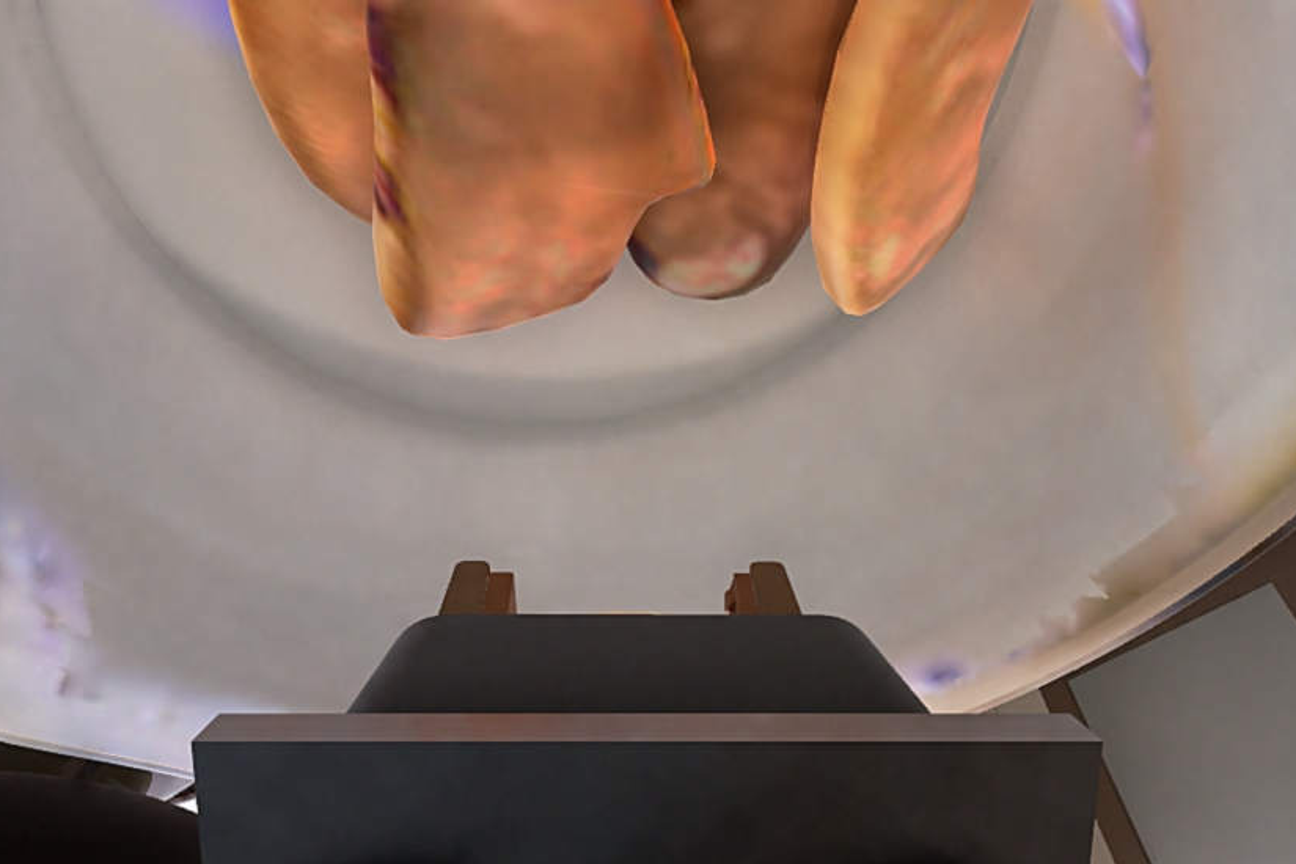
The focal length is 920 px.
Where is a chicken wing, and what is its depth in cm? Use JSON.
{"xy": [479, 150], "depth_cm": 13.3}
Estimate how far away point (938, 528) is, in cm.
16.9
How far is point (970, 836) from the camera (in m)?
0.03
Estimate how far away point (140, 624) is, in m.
0.14
